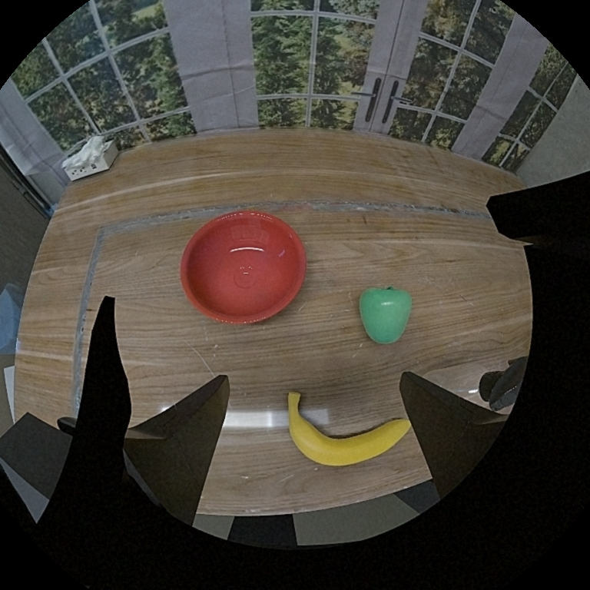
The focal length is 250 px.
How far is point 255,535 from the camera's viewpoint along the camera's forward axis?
330mm

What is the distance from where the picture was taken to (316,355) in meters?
0.318

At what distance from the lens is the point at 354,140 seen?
1.648 ft

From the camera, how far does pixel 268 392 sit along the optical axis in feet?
0.971

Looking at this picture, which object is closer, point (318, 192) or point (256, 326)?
point (256, 326)

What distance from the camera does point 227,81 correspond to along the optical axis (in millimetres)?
363

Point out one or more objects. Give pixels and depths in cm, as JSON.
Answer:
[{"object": "crumpled tissue", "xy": [95, 148], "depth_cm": 37.9}, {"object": "red bowl", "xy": [232, 282], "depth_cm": 34.0}, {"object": "banana", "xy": [308, 445], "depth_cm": 24.6}, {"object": "green apple", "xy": [395, 309], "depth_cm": 27.6}]

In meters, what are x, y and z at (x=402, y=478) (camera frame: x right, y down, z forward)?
(0.152, 0.259, 0.258)

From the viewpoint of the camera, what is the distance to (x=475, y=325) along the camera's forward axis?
35.2 centimetres

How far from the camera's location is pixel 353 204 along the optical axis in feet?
1.375

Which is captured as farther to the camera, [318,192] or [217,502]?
[318,192]

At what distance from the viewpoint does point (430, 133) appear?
51.7 centimetres

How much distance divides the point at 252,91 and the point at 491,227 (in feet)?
2.056

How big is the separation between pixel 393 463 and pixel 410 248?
345 mm

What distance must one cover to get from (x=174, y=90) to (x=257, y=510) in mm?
747

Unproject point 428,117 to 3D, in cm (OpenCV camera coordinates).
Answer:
(35.2, -46.7, 46.9)

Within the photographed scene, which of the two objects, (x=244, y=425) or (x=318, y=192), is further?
(x=318, y=192)

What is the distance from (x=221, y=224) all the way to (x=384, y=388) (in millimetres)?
319
